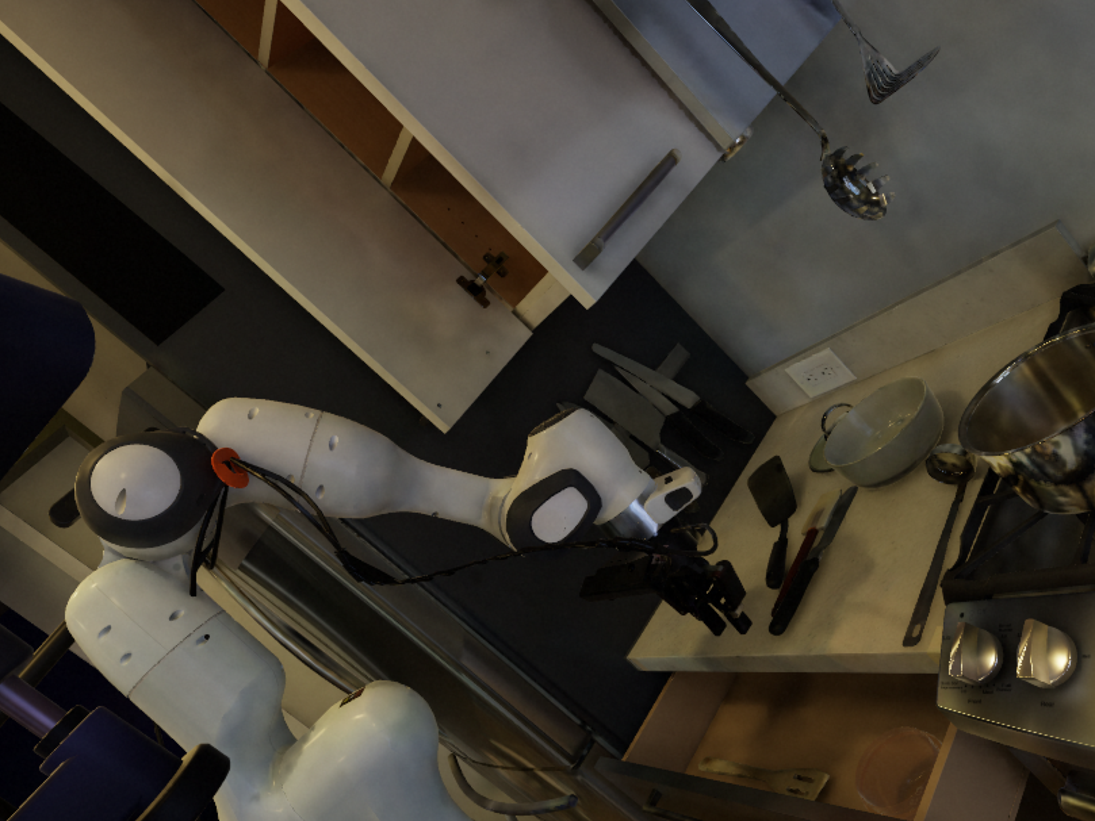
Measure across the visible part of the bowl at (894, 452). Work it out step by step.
Real size ≈ 16.8 cm
Opposite edges: (844, 477), (931, 390)
Size in the image = sqrt((931 - 844)^2 + (477 - 390)^2) = 123 px
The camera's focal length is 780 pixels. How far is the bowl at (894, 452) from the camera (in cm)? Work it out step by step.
Distance = focal length * real size / size in the image = 780 * 16.8 / 123 = 106.5 cm
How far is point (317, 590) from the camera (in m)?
1.315
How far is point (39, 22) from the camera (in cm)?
103.9
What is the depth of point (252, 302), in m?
1.201
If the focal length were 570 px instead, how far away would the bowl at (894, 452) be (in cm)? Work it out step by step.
Distance = focal length * real size / size in the image = 570 * 16.8 / 123 = 77.9 cm
